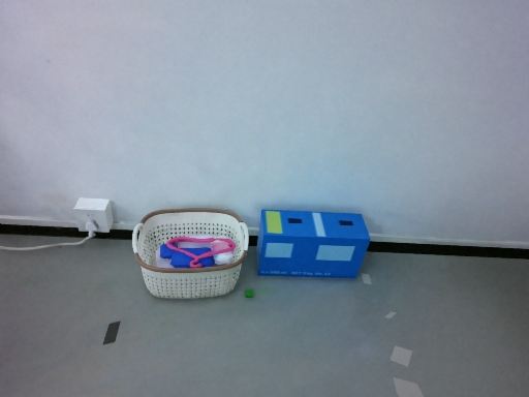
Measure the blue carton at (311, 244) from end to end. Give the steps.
Real span: about 31.8 cm
Opposite edges: (257, 242), (367, 247)
Span in the image = sqrt((367 - 257)^2 + (247 - 242)^2) = 110 px
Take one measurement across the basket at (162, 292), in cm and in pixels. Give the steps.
Real span: about 28.9 cm
Opposite edges: (134, 253), (246, 253)
Span in the image = 246 - 134 = 112 px
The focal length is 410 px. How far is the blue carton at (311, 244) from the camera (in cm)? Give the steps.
Distance from the camera = focal length * real span / span in the image = 410 * 31.8 / 110 = 118.5 cm
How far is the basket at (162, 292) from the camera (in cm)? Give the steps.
Distance from the camera = focal length * real span / span in the image = 410 * 28.9 / 112 = 105.8 cm
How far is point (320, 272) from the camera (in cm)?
122.6
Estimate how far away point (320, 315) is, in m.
1.130
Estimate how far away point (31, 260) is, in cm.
117.7
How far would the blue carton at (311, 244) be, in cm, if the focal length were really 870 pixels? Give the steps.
Distance from the camera = focal length * real span / span in the image = 870 * 31.8 / 110 = 251.5 cm
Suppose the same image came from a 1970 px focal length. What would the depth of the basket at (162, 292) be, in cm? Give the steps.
Distance from the camera = focal length * real span / span in the image = 1970 * 28.9 / 112 = 508.3 cm
